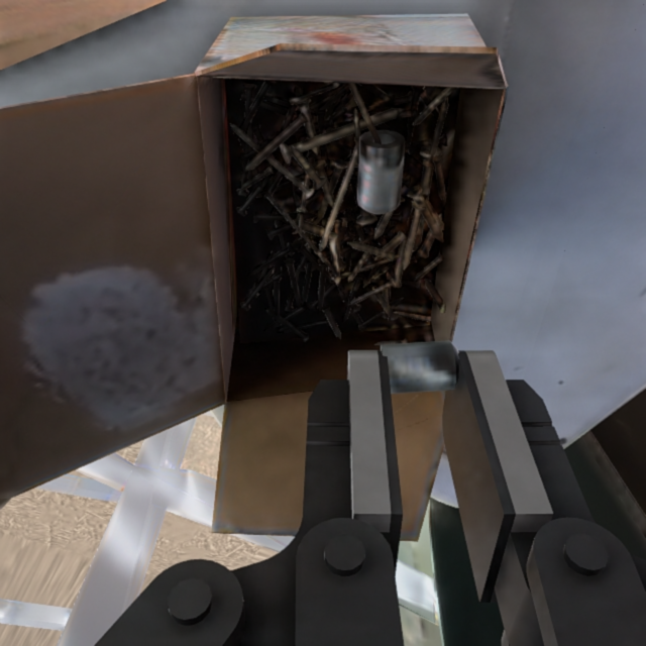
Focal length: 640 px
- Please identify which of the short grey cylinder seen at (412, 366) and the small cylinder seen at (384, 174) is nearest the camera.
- I'd say the short grey cylinder.
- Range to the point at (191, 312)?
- Roughly 15.1 cm.
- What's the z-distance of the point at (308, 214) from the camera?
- It's about 16.4 cm away.
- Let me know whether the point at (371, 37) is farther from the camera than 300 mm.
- No
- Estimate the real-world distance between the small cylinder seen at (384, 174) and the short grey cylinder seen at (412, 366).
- 5.3 cm
